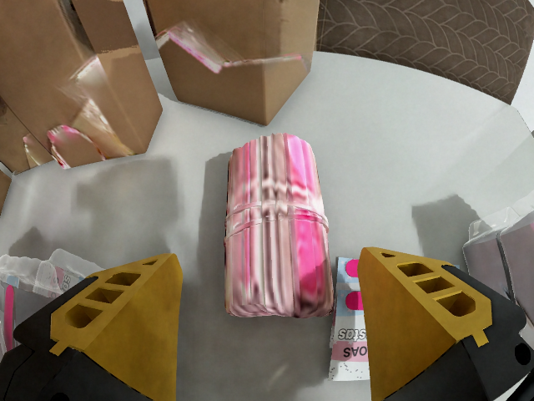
Input: how far r the fingers from pixel (156, 7)
Give it in cm.
Output: 16.1 cm
Input: What's the planar correction from the current tool axis to pixel (50, 145) in cm?
Output: 17.6 cm to the left; 4.0 cm up
Input: Along the gripper's axis, how far is pixel (50, 145) ahead of the jaws in cm?
Output: 6.8 cm
